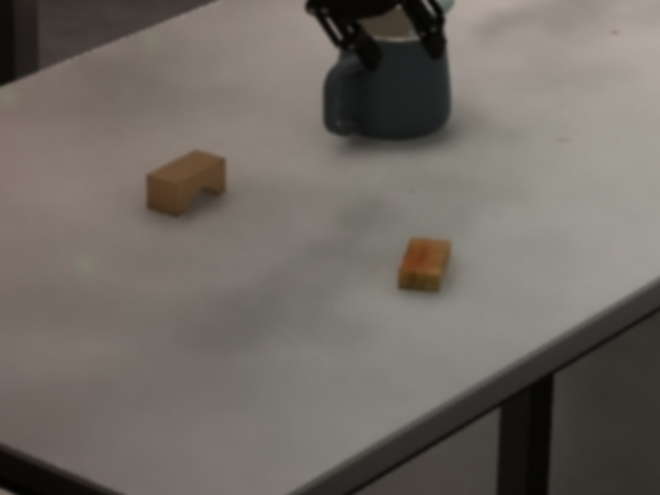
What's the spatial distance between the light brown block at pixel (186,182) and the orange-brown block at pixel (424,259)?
approx 20 cm

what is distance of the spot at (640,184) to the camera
Somewhere near 239 cm.

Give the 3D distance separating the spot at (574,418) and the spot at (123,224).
~106 cm

